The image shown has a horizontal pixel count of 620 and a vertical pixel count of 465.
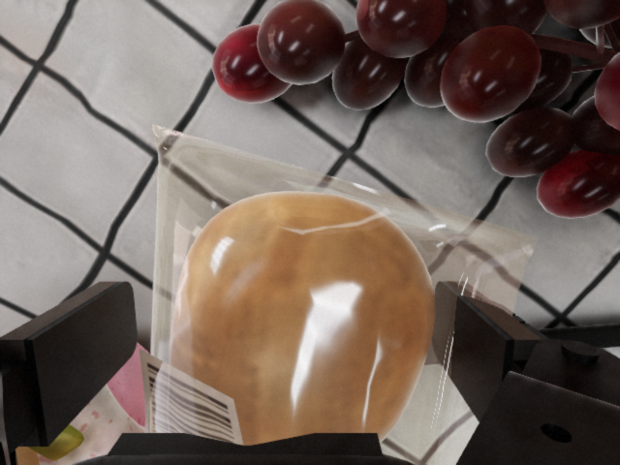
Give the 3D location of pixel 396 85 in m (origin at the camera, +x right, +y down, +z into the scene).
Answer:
(0.024, -0.041, 0.103)

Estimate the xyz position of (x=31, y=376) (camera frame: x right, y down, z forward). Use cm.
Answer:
(-5.1, 2.6, 6.7)

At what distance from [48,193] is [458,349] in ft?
0.440

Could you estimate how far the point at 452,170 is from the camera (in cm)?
11.9

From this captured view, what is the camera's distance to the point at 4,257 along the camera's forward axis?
126mm

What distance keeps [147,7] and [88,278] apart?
9.1 cm

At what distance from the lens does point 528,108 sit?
0.343ft

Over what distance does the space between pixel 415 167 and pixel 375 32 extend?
44 millimetres

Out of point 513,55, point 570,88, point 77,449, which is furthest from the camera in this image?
point 570,88

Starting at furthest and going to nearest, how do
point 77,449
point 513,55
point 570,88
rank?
point 570,88 → point 77,449 → point 513,55

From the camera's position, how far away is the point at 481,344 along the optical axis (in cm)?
7.5

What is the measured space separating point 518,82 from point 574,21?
0.059 ft

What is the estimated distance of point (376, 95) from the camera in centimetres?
10.1

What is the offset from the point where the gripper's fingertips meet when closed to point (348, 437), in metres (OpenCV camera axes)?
(0.012, 0.002, -0.066)

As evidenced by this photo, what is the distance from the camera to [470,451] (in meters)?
0.032

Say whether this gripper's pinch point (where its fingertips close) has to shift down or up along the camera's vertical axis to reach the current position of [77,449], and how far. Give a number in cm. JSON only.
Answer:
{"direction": "down", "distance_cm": 3.5}

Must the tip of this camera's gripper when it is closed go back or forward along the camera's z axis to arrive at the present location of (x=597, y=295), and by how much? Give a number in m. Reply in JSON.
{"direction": "forward", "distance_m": 0.018}

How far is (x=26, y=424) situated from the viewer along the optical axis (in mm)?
66

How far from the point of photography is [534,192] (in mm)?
122

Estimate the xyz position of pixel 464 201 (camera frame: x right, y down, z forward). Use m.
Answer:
(0.051, -0.010, 0.120)

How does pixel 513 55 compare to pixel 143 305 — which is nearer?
pixel 513 55

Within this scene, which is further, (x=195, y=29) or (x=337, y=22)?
(x=195, y=29)

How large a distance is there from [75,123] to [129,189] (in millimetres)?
27

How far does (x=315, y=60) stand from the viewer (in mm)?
84

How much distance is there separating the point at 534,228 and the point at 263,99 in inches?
3.85

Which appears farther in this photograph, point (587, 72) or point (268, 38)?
point (587, 72)

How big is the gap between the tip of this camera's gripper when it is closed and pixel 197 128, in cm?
6.3
